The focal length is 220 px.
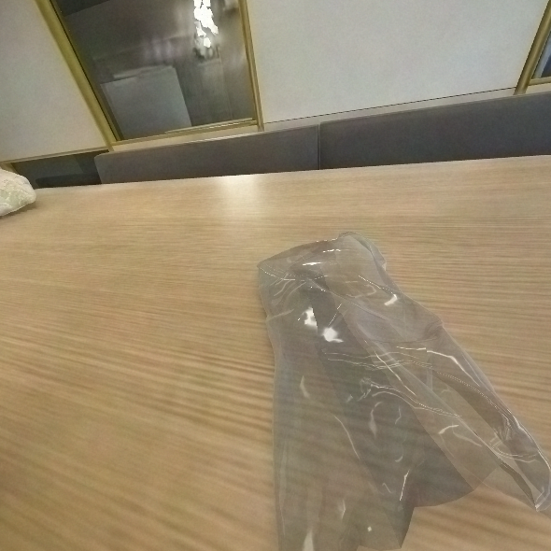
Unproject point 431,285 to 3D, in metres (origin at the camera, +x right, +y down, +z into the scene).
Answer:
(0.130, 0.002, 0.188)

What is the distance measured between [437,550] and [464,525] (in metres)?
0.014

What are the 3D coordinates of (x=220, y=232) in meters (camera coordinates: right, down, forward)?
(-0.081, -0.072, 0.305)

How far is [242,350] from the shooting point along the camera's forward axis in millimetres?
165

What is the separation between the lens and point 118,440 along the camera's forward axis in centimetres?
13.5

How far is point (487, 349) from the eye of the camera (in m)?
0.147

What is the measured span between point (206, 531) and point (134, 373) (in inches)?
3.81

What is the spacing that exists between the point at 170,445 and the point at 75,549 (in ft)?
0.139

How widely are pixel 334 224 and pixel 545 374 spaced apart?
207mm

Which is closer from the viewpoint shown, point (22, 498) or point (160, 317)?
point (22, 498)

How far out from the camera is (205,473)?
0.398ft

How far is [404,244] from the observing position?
234 millimetres

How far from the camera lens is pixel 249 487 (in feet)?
0.380

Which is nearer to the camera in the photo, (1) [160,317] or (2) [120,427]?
(2) [120,427]

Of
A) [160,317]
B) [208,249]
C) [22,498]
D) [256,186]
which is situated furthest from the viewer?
[256,186]

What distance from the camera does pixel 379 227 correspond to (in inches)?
10.41

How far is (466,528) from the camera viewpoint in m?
0.102

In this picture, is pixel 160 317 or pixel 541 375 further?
pixel 160 317

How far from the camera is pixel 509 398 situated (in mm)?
128

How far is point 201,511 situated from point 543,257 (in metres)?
0.306

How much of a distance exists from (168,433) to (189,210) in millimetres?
345

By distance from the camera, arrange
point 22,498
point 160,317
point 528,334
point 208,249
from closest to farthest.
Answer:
point 22,498
point 528,334
point 160,317
point 208,249

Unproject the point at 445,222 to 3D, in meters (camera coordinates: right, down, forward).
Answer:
(0.201, -0.070, 0.255)
